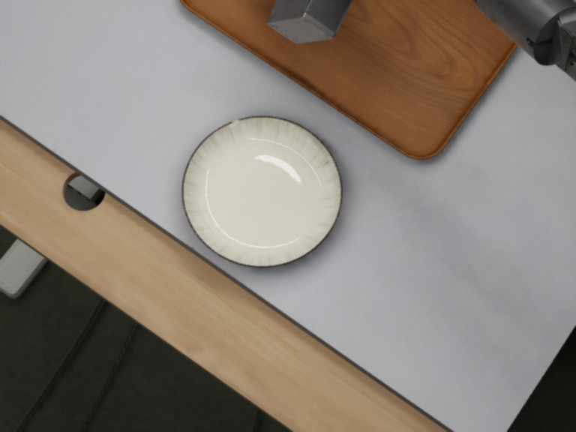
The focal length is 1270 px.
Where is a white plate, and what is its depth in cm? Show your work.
Location: (234, 191)
Edges: (207, 247), (317, 136)
Apparent span = sqrt((317 - 207)^2 + (247 - 136)^2) = 156 px
Actual span ≈ 18.1 cm
Depth = focal length * actual span / apparent span = 1270 * 18.1 / 156 = 147.4 cm
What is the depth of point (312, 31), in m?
1.356
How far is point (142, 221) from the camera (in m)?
1.480
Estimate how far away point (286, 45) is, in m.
1.527
